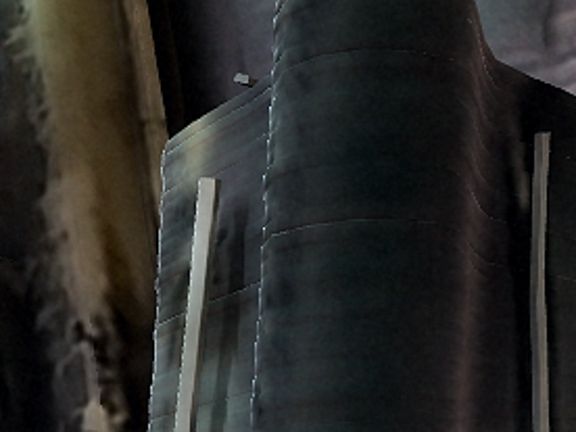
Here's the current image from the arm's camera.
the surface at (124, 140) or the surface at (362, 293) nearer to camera It looks like the surface at (362, 293) is nearer.
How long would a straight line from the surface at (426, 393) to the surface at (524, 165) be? Straight line: 41mm.
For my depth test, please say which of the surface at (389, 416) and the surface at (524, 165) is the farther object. The more distant is the surface at (524, 165).
